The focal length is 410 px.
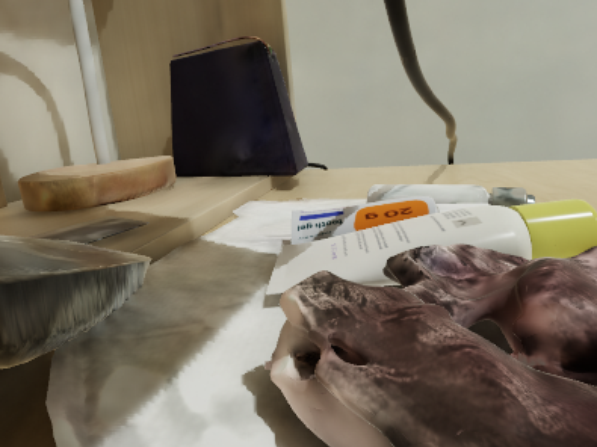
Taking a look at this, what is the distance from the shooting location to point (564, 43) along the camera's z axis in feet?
3.316

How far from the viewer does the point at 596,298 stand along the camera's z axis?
8.8cm

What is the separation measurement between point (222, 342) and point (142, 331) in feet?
0.102

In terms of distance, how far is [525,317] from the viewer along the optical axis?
9.3 cm

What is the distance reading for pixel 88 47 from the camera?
35.7cm

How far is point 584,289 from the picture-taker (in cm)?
9.1

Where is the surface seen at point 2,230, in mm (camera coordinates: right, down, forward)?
(-197, 4, 253)

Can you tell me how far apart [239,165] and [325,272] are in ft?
0.977

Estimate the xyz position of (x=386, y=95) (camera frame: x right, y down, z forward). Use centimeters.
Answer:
(23.2, -35.8, 114.1)

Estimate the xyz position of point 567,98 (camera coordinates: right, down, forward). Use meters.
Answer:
(0.647, -0.309, 1.043)

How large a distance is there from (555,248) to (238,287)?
0.390 ft

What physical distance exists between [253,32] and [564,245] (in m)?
0.377

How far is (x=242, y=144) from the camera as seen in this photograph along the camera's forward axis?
0.375 m

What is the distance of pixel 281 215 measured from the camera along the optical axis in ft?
0.905

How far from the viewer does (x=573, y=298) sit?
8.8 centimetres

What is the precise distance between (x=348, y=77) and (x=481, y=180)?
884 mm

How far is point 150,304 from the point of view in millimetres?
159
